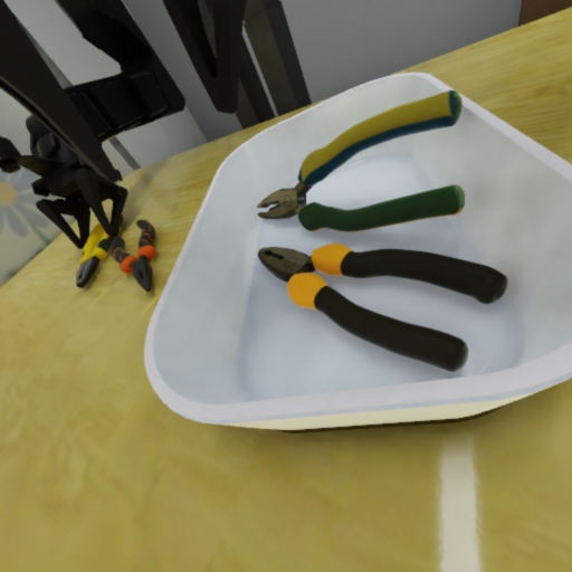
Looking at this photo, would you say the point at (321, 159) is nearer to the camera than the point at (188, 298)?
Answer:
No.
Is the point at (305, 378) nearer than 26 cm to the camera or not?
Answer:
Yes.
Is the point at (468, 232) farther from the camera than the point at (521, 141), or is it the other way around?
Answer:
The point at (468, 232).
